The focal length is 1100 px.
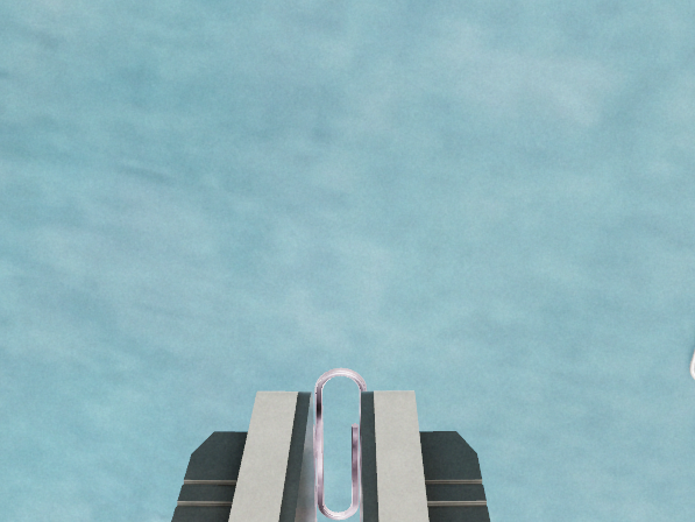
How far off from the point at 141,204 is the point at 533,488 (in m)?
0.10

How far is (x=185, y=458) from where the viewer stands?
0.23 metres

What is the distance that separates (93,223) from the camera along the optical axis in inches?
8.44

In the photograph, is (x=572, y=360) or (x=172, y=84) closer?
(x=172, y=84)

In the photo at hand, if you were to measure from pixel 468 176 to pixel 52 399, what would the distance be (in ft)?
0.32

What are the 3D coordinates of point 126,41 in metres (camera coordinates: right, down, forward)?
(-0.040, -0.040, 0.201)

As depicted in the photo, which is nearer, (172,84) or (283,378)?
(172,84)

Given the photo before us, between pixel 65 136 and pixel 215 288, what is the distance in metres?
0.04

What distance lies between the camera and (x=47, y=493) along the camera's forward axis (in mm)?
238

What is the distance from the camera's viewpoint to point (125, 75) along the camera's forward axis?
203 mm

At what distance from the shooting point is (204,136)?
208 millimetres

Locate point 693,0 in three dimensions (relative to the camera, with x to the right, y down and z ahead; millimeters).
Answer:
(63, -47, 199)

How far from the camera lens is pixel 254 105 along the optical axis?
0.675ft

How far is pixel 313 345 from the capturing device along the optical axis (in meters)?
0.23

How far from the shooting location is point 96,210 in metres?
0.21

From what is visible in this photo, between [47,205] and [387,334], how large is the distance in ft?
0.23
